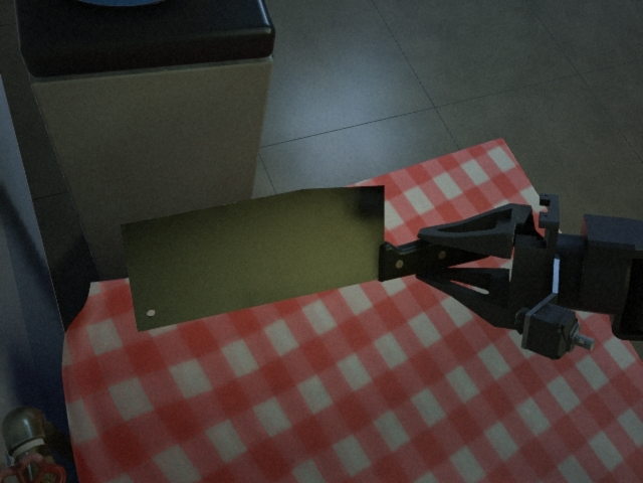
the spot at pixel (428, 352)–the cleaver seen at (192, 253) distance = 382 millimetres.
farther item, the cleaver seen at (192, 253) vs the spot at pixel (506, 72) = The spot at pixel (506, 72).
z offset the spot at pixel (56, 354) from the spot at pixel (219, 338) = 464 millimetres.
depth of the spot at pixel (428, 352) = 695 millimetres.
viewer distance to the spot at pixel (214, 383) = 634 millimetres.
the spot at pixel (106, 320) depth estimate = 643 millimetres.
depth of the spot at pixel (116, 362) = 624 millimetres.
